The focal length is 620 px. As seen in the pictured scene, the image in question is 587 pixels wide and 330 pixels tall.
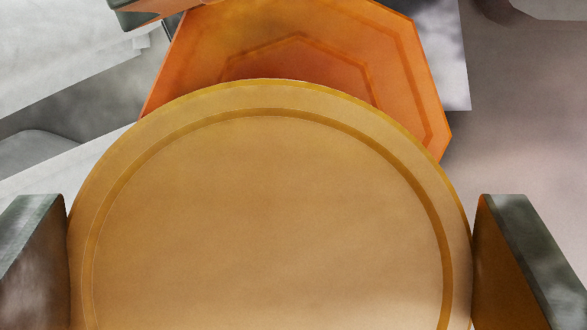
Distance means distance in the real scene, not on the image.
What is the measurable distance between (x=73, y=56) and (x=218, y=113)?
23.32 inches

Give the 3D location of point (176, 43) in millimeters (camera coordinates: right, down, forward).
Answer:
(-25, -26, 131)

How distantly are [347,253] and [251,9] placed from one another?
5.9 centimetres

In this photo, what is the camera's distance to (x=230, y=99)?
0.311 feet

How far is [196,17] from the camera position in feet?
0.43

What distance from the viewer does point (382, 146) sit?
0.10 meters

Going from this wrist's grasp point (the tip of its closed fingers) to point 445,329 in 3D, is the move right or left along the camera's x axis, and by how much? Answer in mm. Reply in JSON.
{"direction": "right", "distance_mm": 29}

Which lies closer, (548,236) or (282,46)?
(548,236)

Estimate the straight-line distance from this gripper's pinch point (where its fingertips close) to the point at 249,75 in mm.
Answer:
39

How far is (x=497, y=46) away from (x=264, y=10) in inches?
2.04

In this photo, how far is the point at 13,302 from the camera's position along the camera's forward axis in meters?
0.08

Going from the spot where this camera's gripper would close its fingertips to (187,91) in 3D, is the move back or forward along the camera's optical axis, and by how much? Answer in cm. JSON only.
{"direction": "forward", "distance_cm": 2.5}

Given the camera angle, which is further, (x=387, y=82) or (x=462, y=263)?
(x=387, y=82)

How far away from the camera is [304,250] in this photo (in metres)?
0.10

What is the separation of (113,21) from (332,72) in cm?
61.5

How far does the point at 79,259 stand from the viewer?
9.9cm

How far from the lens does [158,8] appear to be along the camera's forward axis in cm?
10.2

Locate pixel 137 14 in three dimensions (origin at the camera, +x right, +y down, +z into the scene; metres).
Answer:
(-0.028, -0.027, 0.112)

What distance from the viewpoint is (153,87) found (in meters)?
0.13

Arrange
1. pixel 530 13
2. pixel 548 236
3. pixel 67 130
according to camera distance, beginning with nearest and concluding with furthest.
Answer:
pixel 548 236 < pixel 530 13 < pixel 67 130

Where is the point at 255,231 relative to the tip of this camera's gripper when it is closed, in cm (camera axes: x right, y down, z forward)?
(-0.2, 0.0, -0.9)

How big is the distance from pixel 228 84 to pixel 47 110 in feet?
3.15

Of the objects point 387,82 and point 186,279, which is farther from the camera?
point 387,82

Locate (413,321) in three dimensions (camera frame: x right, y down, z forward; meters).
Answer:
(0.020, 0.026, 0.102)

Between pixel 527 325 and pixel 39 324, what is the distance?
6.6 centimetres

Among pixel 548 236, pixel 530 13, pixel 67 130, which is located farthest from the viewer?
pixel 67 130

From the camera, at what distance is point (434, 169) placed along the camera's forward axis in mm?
97
